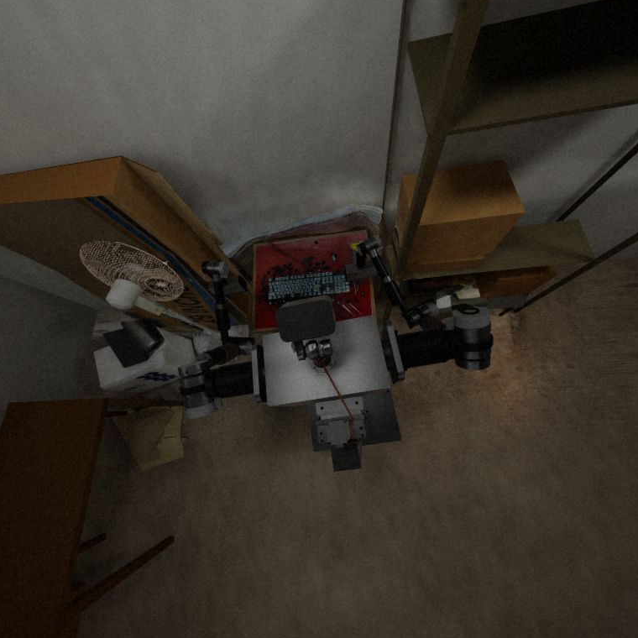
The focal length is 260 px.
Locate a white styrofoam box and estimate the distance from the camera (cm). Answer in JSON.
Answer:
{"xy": [180, 352], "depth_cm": 203.2}

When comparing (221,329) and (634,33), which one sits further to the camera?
(221,329)

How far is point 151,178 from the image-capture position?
100.7cm

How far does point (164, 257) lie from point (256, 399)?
3.417ft

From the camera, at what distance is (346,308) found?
52.12 inches

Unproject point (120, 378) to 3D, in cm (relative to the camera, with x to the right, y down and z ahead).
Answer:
(-136.8, 41.0, 182.4)

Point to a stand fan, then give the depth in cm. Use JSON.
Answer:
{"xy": [202, 340], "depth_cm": 223.8}

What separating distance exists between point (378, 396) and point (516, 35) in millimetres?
1477

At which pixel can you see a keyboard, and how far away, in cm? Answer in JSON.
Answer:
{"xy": [336, 282], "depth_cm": 136.2}

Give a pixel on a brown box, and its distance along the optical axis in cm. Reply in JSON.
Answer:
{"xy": [464, 260], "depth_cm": 126.2}

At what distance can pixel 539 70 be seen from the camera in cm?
61.7

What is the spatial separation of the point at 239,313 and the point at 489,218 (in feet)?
5.378

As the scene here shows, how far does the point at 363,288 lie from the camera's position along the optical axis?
1.348 meters

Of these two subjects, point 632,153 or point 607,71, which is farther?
point 632,153

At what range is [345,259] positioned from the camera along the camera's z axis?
4.642 feet

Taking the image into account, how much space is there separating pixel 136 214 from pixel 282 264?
2.242ft

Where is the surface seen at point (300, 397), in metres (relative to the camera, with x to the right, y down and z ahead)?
(-0.041, 0.188, 0.629)

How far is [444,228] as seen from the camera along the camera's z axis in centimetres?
105.0

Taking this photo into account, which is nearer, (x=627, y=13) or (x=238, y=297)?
(x=627, y=13)

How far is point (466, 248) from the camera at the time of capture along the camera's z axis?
1.197 meters

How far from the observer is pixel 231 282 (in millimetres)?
1149
